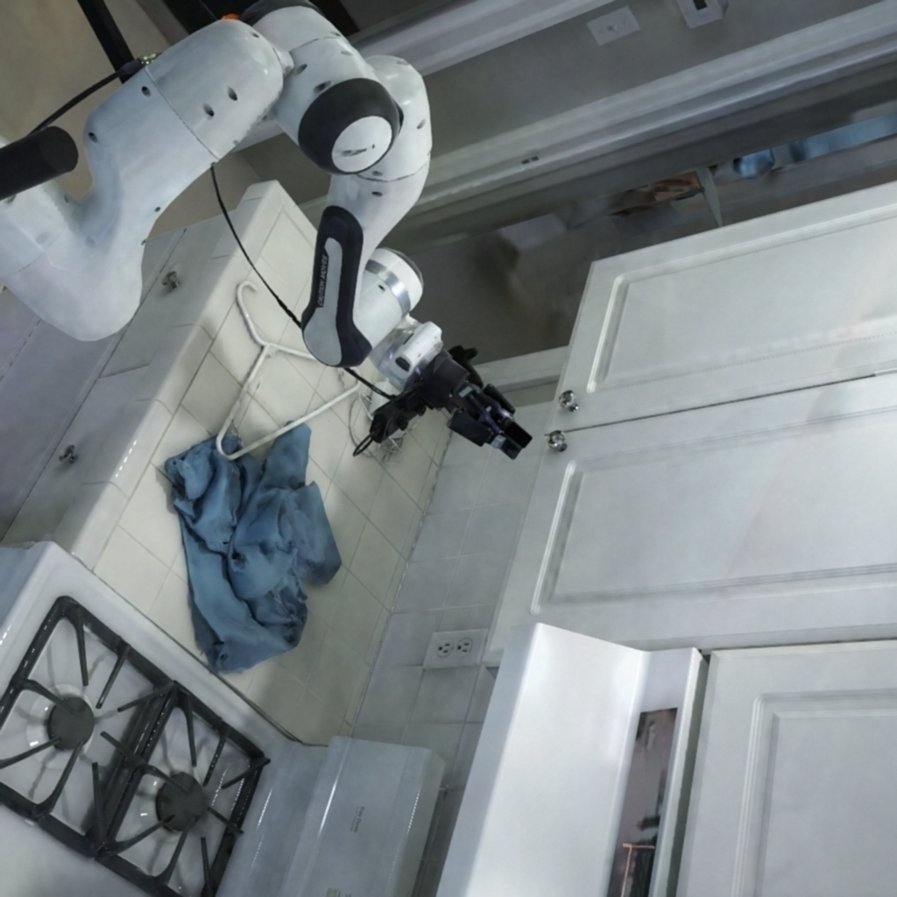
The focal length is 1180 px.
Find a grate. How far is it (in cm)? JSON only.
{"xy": [184, 702], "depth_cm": 167.2}
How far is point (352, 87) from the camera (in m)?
1.155
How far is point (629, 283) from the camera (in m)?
1.849
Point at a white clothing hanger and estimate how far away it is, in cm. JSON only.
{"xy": [267, 348], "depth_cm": 192.6}
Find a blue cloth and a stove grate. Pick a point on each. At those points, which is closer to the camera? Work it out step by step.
Blue cloth: at (282, 529), depth ≈ 181.1 cm
Stove grate: at (52, 825), depth ≈ 147.7 cm
Comparison: 147.7 < 181.1
Closer: stove grate
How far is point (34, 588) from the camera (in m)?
1.508
